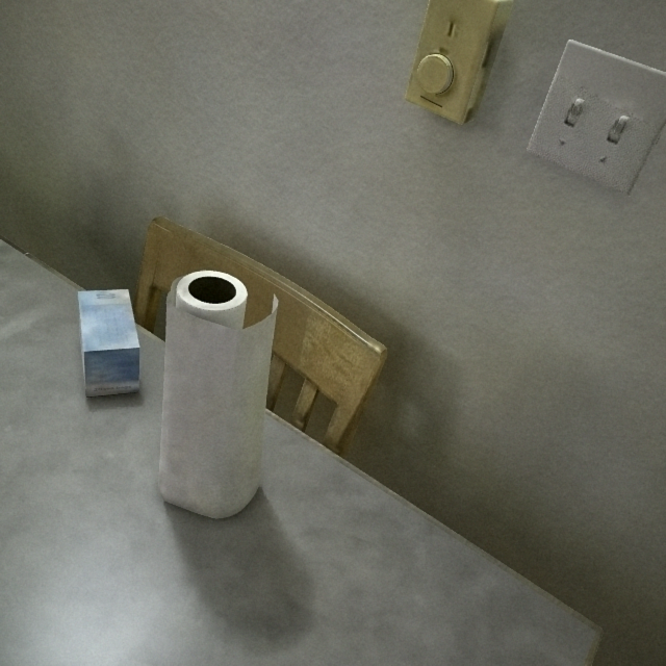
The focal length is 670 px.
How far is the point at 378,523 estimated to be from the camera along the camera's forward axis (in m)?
0.80

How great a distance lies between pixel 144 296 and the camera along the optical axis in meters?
1.03

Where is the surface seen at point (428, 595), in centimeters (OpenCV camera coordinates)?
(10.4, 28.8, 73.7)

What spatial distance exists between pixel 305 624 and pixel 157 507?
21.2 centimetres

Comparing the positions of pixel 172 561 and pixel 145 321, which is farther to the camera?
pixel 145 321

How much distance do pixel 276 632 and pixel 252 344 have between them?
11.58 inches

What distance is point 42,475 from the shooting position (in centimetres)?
76.6

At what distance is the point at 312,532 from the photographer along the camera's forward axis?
2.540ft

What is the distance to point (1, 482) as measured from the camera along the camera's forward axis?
29.49 inches

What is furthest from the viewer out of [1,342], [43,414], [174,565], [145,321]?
[145,321]

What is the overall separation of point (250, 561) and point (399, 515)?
0.632 ft

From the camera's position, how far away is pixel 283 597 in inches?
27.69

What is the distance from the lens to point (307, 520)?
785 millimetres

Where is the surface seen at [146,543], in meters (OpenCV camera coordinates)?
(-0.201, 0.226, 0.723)

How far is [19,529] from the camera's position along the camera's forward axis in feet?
2.32

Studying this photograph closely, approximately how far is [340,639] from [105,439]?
367 mm

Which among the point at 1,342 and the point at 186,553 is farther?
the point at 1,342

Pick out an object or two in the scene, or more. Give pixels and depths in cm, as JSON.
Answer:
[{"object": "white paper towel roll", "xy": [200, 414], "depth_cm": 66.9}, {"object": "light blue tea box", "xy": [103, 362], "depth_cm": 84.3}]
